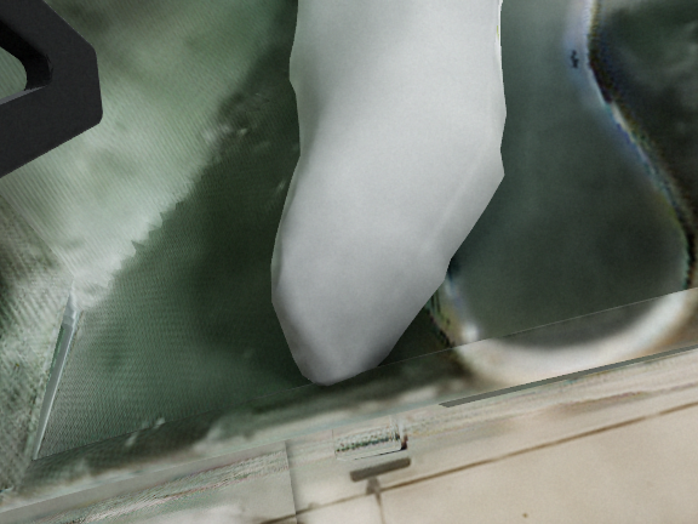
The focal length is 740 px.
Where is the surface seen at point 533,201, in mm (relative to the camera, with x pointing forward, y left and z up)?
(240, -61, 20)

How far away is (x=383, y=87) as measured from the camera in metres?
0.225

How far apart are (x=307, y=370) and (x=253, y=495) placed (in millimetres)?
773

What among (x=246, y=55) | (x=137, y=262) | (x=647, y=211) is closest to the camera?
(x=647, y=211)

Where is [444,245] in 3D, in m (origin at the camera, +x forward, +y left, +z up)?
(0.222, -0.029, 0.005)

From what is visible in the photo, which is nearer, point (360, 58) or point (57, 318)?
point (360, 58)

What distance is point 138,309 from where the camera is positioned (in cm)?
29.7

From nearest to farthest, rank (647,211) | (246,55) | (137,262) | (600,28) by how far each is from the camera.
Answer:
(647,211) → (600,28) → (137,262) → (246,55)

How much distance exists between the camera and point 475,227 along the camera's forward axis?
243 mm

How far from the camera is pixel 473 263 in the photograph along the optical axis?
0.766ft

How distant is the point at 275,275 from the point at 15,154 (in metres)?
0.114

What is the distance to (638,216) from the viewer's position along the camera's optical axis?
0.726 feet

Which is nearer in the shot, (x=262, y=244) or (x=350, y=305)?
(x=350, y=305)

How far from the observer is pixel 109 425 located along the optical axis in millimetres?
261

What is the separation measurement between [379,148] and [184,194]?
13.8cm

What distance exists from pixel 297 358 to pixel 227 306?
0.057 meters

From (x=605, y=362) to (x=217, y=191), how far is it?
0.611 feet

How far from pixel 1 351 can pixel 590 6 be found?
256mm

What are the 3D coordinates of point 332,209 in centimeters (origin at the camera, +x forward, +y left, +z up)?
(21.9, 0.5, 1.6)

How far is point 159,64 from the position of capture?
31.8 centimetres

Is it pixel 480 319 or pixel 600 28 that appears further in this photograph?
pixel 600 28

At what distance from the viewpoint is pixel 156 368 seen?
0.881ft

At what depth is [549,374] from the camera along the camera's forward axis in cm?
20.4
